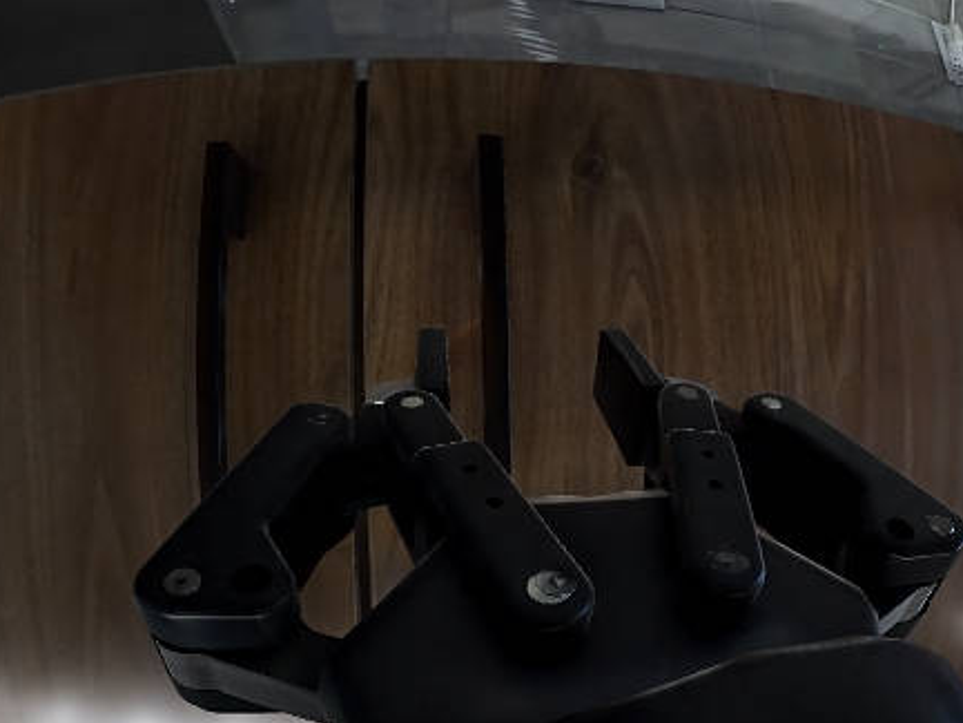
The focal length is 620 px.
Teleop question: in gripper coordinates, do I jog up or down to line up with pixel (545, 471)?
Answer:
Shift down.
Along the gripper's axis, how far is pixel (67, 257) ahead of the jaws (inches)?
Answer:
4 in more.
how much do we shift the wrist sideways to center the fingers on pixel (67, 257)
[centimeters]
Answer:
19 cm to the left, approximately.
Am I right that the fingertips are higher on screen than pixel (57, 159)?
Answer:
No.
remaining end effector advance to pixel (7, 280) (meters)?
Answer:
0.09 m more.
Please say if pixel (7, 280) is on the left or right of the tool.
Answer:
left
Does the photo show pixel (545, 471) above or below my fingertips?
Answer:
In the photo, pixel (545, 471) is below the fingertips.
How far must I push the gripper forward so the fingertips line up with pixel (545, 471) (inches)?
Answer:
Roughly 2 in ahead of the tips.
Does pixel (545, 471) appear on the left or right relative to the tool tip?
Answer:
For pixel (545, 471), it's right.
